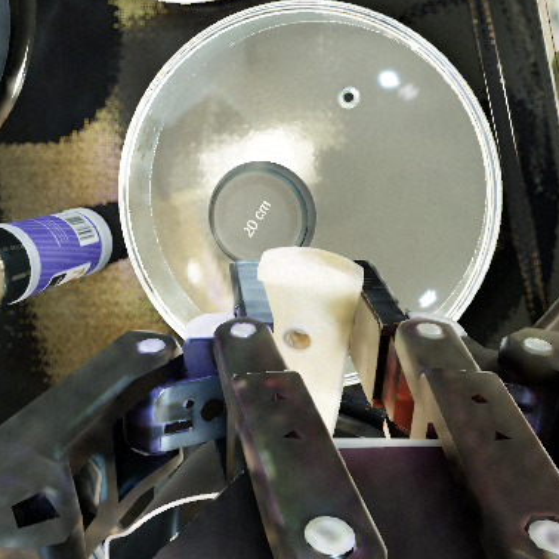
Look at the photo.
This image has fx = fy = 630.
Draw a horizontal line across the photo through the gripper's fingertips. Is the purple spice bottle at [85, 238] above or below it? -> above
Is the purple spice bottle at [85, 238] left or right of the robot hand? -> left
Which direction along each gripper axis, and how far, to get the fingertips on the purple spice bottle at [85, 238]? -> 3.8 in to the left / 2.4 in down / 8.3 in forward
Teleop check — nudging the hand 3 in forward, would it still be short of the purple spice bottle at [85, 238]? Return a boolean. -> true
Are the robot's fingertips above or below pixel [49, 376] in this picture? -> above
